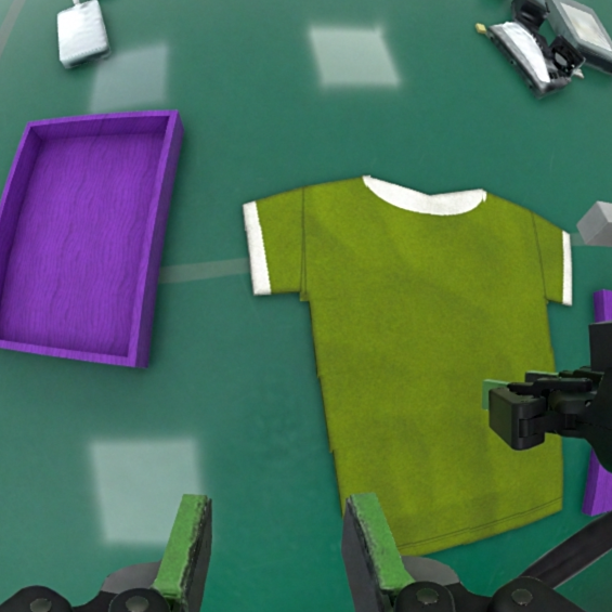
the box at x=77, y=267 vs point x=160, y=25 nearer	the box at x=77, y=267
sensor-to-point x=392, y=222 distance	0.408 meters
the white router at x=93, y=43 distance from viewpoint	0.402 meters
measured depth of point x=42, y=571	0.300 meters
measured distance the white router at x=93, y=43 to the box at x=77, y=267	0.335 meters
depth reading for point x=415, y=559	0.075 meters
